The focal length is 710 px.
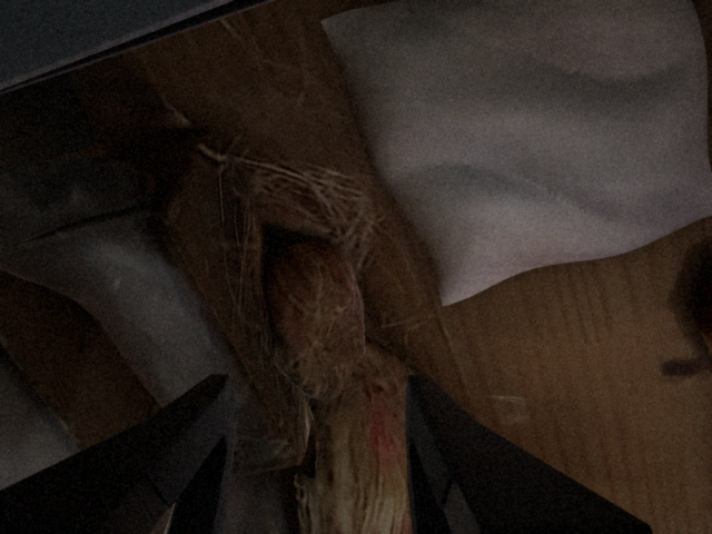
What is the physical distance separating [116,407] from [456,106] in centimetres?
21.7

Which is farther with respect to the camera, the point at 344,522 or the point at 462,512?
the point at 344,522

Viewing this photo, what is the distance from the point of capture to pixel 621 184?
0.30 metres

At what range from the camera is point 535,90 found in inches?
11.09

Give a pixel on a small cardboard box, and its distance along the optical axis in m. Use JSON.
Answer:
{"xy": [203, 236], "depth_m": 0.273}

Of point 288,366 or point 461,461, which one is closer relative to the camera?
point 461,461

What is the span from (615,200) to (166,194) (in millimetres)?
186

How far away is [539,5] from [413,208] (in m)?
0.10

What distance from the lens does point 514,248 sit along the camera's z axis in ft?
1.06

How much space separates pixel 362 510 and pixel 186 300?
0.13 metres

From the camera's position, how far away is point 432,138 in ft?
0.97

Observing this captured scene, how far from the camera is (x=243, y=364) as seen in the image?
0.30 meters

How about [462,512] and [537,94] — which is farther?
[537,94]

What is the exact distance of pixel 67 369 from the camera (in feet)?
1.06

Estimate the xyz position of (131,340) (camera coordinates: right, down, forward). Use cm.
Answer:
(-10.0, 3.3, 31.7)

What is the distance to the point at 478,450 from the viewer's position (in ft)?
0.36

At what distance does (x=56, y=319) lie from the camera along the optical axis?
32.3cm

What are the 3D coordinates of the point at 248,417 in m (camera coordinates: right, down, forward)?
(-0.047, 0.065, 0.310)
